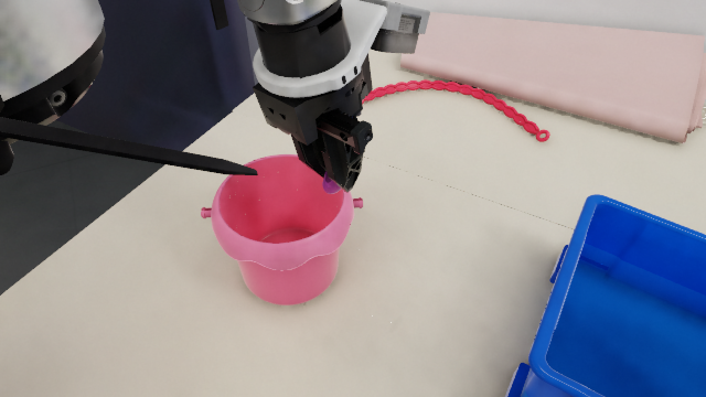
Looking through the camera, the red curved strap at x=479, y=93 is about 64.8 cm away.
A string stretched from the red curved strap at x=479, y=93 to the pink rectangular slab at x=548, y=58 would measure 11.5 cm.
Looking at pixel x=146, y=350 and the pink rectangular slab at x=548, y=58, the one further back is the pink rectangular slab at x=548, y=58.
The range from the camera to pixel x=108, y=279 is 41.5 cm.
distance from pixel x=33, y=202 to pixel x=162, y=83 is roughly 65.4 cm
